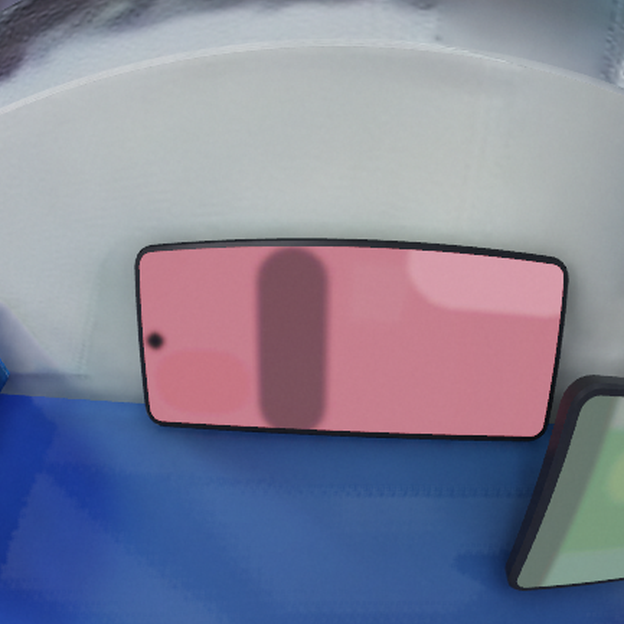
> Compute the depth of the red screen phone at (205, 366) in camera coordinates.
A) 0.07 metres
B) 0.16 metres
B) 0.16 metres
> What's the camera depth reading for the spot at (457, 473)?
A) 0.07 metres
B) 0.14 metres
B) 0.14 metres
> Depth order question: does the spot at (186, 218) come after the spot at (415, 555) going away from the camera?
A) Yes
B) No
A) Yes
